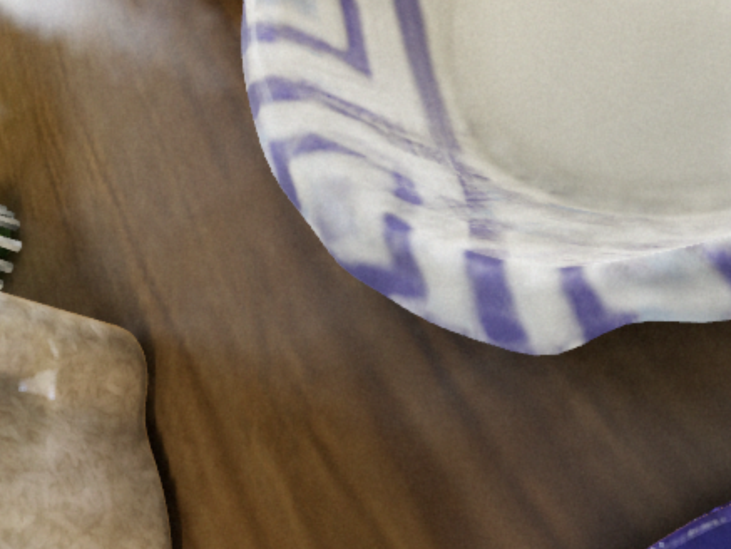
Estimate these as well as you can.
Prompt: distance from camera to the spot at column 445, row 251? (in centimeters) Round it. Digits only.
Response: 10

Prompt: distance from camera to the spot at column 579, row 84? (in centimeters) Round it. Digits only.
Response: 14

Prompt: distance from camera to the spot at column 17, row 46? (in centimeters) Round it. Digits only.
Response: 29

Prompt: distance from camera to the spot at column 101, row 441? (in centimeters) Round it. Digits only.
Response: 16

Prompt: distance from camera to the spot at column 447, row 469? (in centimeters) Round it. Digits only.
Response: 14

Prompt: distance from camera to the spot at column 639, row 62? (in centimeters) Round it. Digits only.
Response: 13

